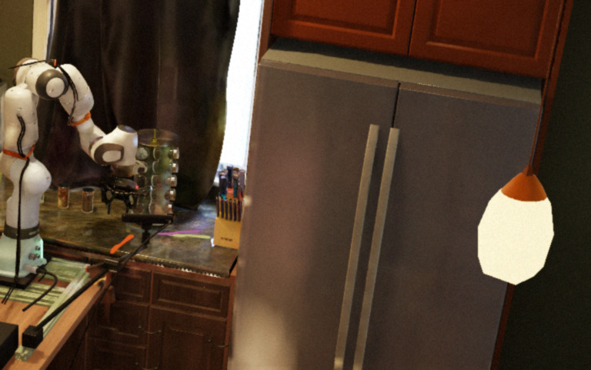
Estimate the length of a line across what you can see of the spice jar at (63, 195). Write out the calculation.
Actual size ≈ 10.0 cm
Edges: (63, 183), (63, 208)
Size in the image = 208 - 183 = 25 px
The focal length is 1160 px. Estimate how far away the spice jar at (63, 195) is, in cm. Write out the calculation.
Depth = focal length · actual size / size in the image = 1160 · 10.0 / 25 = 464.0 cm
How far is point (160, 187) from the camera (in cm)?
443.8
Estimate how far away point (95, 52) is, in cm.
464.8
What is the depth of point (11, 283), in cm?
392.2
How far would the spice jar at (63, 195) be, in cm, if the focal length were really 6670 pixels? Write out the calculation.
Depth = focal length · actual size / size in the image = 6670 · 10.0 / 25 = 2668.0 cm
